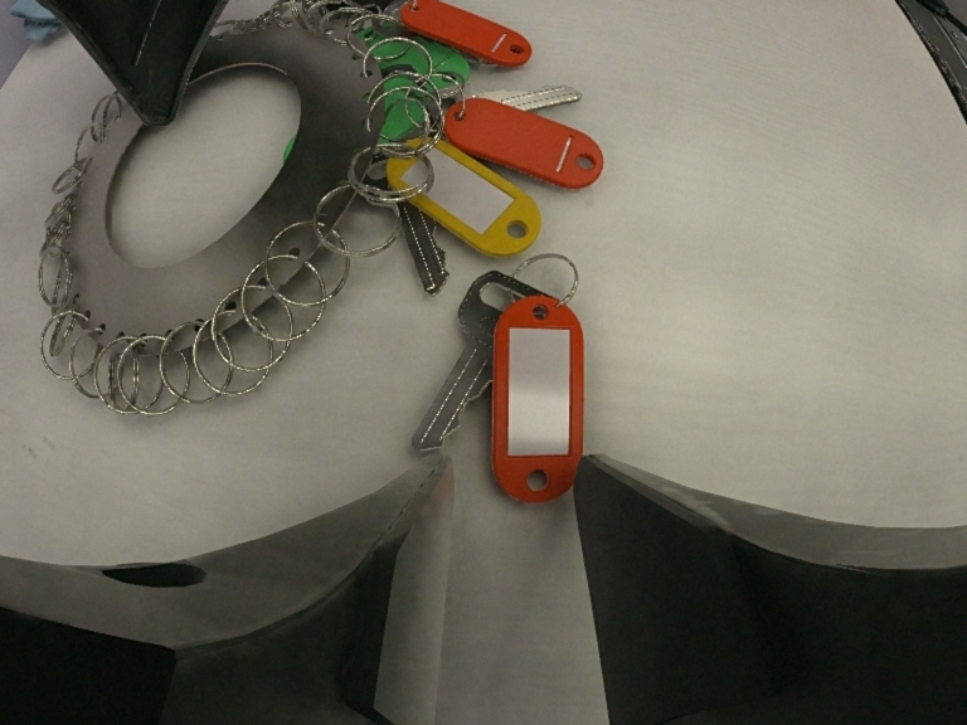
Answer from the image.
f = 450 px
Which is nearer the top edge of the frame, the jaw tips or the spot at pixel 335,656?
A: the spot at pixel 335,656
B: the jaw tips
B
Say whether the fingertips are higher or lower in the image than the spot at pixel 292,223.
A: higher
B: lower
B
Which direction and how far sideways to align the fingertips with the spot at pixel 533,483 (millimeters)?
right by 5 millimeters
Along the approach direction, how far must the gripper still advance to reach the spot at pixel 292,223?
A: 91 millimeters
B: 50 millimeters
B
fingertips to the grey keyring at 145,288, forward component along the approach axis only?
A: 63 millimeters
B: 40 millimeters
B
